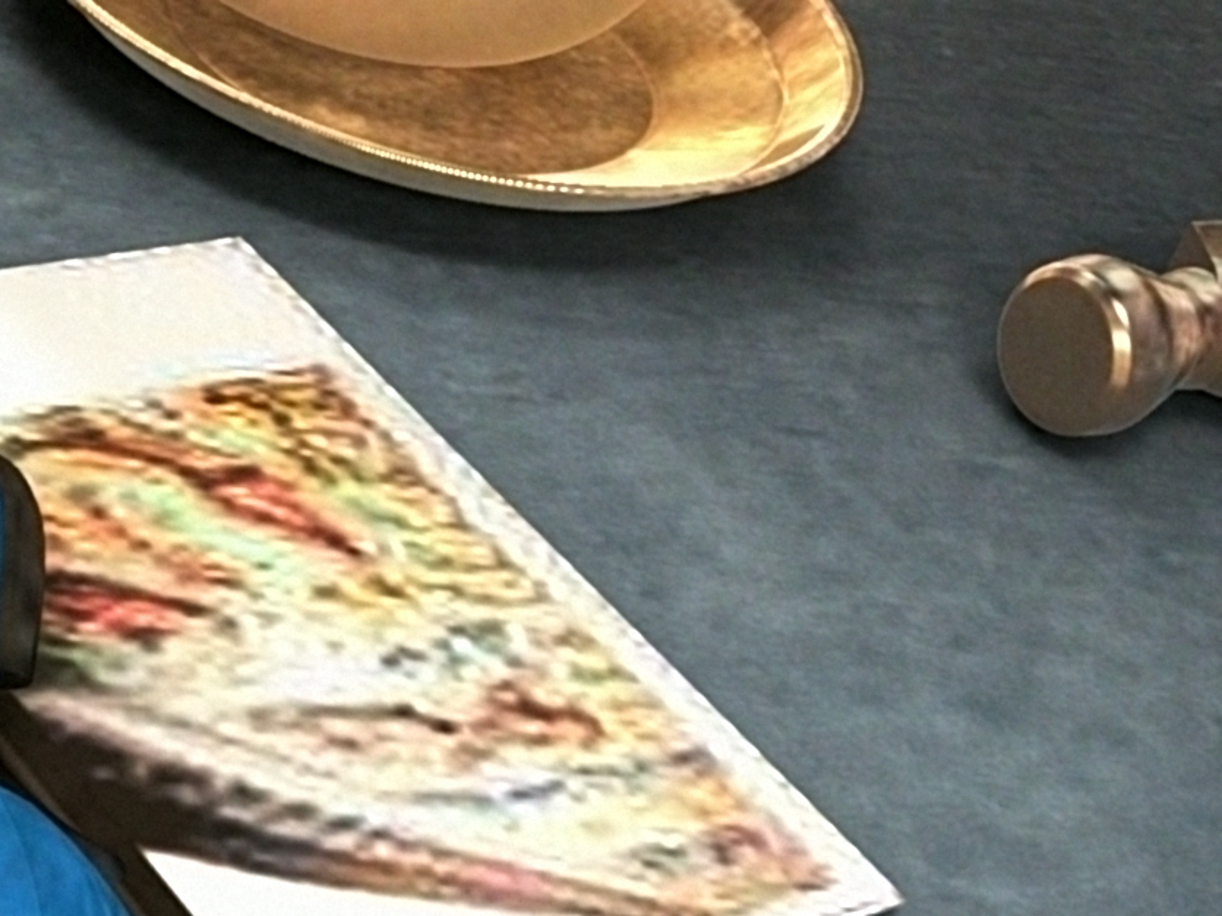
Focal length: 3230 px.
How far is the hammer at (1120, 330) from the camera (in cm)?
46.4
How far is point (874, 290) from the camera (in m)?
0.488
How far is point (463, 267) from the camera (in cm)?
46.1
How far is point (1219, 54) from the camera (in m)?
0.596
